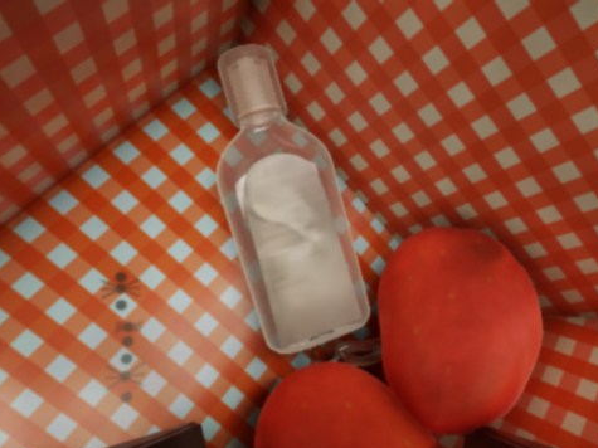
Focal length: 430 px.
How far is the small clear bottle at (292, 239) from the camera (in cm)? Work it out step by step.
Real size ~ 6.9 cm
Opposite edges: (257, 113), (321, 343)
Apparent size = sqrt((321 - 257)**2 + (343 - 113)**2) = 239 px
Depth = focal length * real size / apparent size = 430 * 6.9 / 239 = 12.4 cm
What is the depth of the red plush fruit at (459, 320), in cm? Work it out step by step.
Real size ~ 5.7 cm
Opposite edges: (452, 227), (469, 433)
Apparent size = sqrt((469 - 452)**2 + (433 - 227)**2) = 207 px
Depth = focal length * real size / apparent size = 430 * 5.7 / 207 = 11.8 cm
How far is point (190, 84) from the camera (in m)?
0.133
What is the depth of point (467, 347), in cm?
10.4
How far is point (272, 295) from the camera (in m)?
0.120
